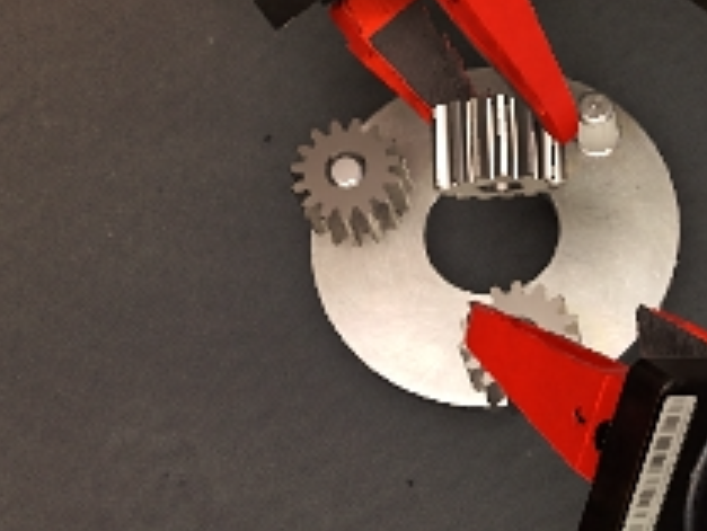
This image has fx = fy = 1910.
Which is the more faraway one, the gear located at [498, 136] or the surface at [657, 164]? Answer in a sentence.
Of the gear located at [498, 136] and the surface at [657, 164], the one farther from the camera is the surface at [657, 164].

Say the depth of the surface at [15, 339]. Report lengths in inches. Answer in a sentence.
The camera sees the surface at [15, 339] at a depth of 29.3 inches.

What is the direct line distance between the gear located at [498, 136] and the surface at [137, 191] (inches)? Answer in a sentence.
The surface at [137, 191] lies at a distance from the gear located at [498, 136] of about 8.2 inches.

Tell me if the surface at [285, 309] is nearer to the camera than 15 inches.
no

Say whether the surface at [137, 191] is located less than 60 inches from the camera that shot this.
yes

